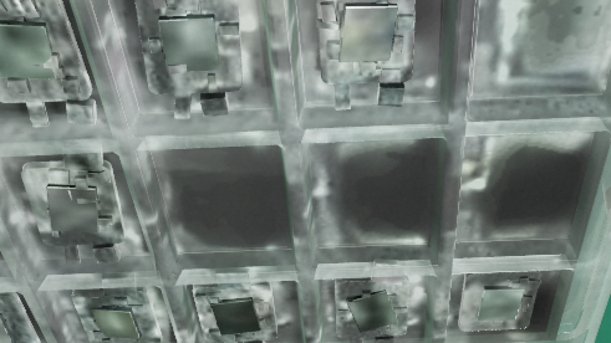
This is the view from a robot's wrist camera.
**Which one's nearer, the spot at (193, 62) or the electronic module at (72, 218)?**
The spot at (193, 62) is nearer.

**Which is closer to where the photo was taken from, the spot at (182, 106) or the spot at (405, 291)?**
The spot at (182, 106), it seems.

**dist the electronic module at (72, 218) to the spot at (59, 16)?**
approx 8.1 centimeters

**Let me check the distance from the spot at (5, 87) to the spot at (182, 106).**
About 5.2 centimeters.

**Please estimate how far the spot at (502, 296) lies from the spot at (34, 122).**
About 18.4 centimeters.

